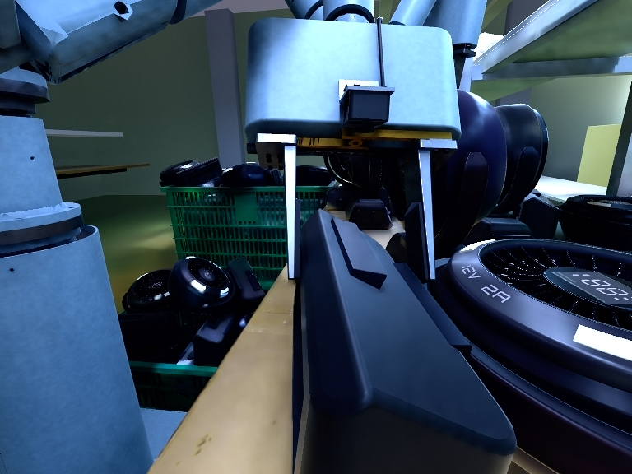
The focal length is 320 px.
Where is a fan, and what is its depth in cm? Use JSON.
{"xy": [192, 281], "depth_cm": 88.4}
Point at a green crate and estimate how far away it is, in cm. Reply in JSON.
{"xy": [184, 375], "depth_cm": 85.8}
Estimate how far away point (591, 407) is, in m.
0.132
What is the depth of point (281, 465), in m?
0.220
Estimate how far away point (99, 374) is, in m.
0.409
